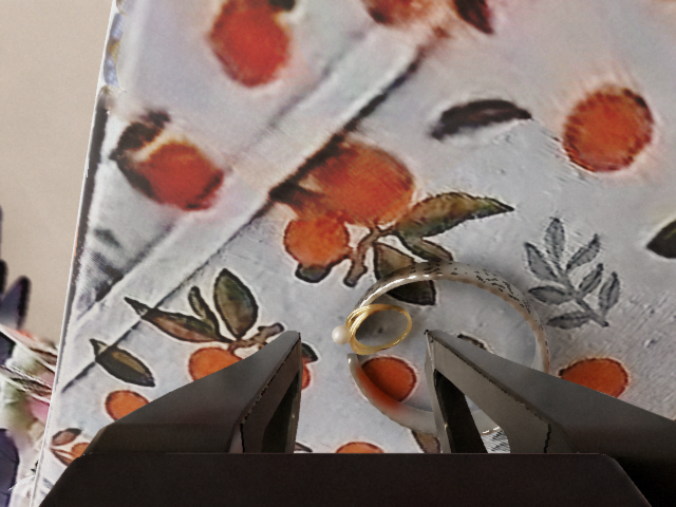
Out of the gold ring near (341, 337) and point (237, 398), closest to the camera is point (237, 398).
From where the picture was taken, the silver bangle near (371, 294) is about 135 mm away.
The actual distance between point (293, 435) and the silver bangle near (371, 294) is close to 48 mm.
